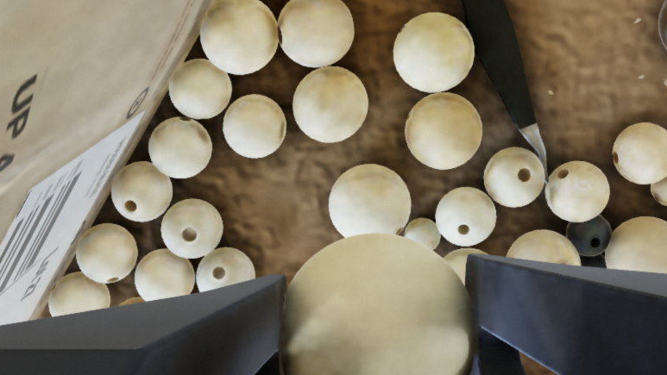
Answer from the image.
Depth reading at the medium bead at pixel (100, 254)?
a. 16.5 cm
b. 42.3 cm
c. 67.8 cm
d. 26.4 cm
d. 26.4 cm

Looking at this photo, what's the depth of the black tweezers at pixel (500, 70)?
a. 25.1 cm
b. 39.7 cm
a. 25.1 cm

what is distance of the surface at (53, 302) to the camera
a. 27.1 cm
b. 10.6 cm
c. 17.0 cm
a. 27.1 cm

